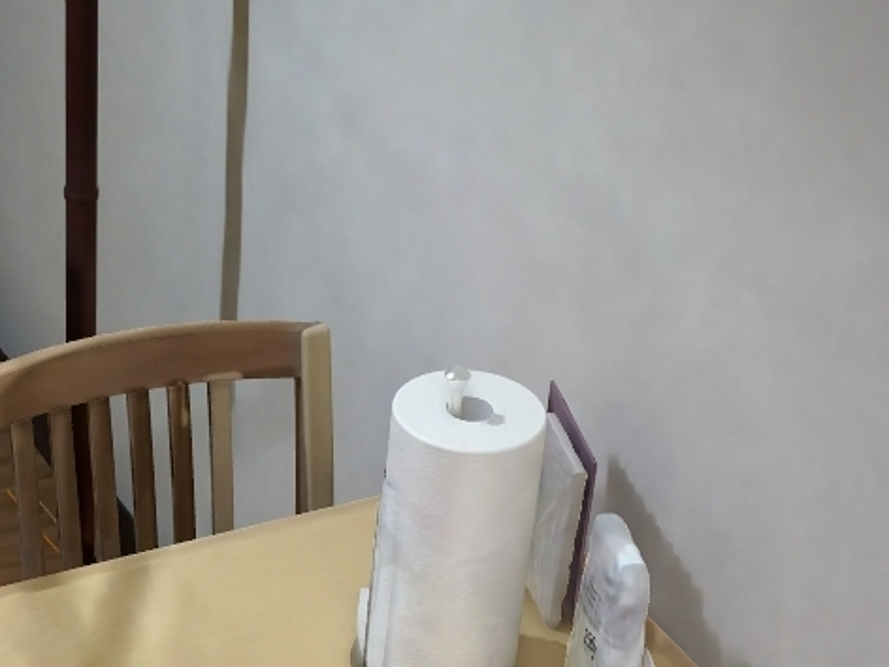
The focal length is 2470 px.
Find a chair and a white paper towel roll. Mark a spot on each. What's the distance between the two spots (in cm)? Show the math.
Chair: pixel (136, 349), depth: about 262.5 cm
White paper towel roll: pixel (458, 473), depth: about 215.5 cm
Gap in the image plane: about 34.1 cm
Depth gap = 262.5 - 215.5 = 47.0 cm
Total distance = sqrt(gap in the image plane^2 + depth gap^2) = sqrt(34.1^2 + 47.0^2) = 58.1 cm
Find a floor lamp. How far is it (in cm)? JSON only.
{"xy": [78, 240], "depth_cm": 302.4}
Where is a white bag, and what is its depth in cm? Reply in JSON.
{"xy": [626, 590], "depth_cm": 219.0}
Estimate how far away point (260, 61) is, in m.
2.973
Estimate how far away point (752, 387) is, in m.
2.214
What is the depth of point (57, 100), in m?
3.614
